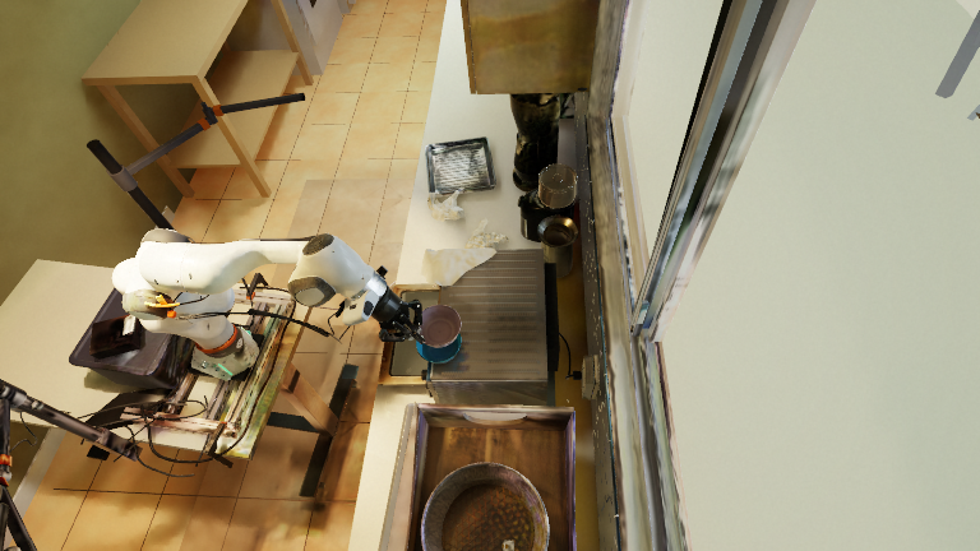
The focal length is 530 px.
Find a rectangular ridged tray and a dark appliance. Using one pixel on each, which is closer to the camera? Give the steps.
Rectangular ridged tray: pixel (449, 174), depth ~ 207.1 cm
Dark appliance: pixel (541, 149), depth ~ 184.1 cm
Compare the depths: 184.1 < 207.1
Answer: dark appliance
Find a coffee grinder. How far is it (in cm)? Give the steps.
Location: (556, 180)
Edge pixels: (518, 200), (574, 204)
Size in pixels = sqrt((574 - 518)**2 + (204 - 200)**2) = 56 px
Actual size ~ 18.6 cm
Depth = focal length * actual size / size in pixels = 530 * 18.6 / 56 = 176.0 cm
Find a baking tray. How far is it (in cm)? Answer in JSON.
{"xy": [488, 161], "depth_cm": 211.8}
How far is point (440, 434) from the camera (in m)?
1.197
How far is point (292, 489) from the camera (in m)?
2.355
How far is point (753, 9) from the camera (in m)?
0.600
